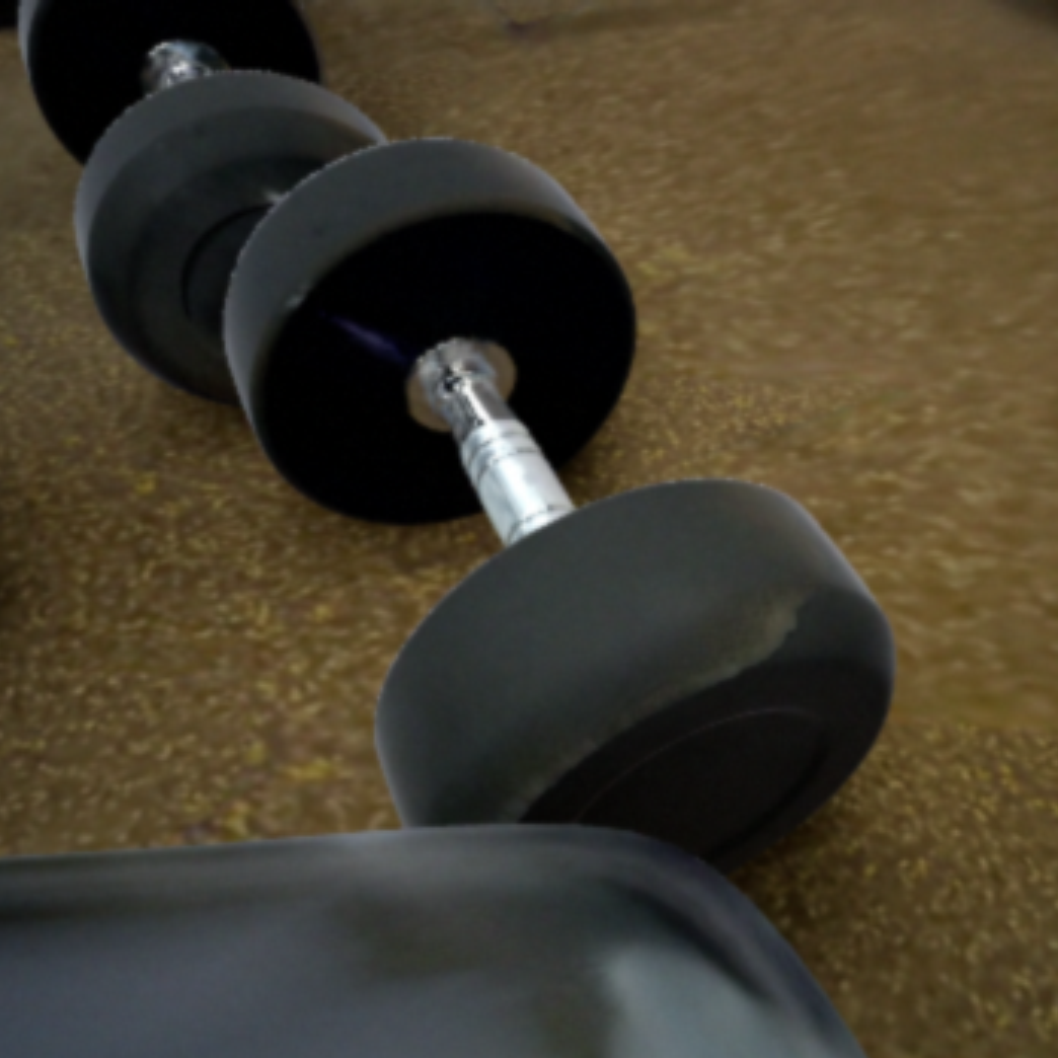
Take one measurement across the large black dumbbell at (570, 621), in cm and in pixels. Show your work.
Real span ≈ 29.5 cm
Opposite edges: (264, 217), (751, 859)
Span in pixels = √((751 - 264)² + (859 - 217)²) = 806 px
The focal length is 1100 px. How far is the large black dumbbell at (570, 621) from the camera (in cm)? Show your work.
Distance = focal length × real span / span in pixels = 1100 × 29.5 / 806 = 40.3 cm
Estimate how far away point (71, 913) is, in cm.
12.3
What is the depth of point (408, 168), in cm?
40.9
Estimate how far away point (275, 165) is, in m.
0.455
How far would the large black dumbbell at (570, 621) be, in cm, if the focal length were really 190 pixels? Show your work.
Distance = focal length × real span / span in pixels = 190 × 29.5 / 806 = 7.0 cm
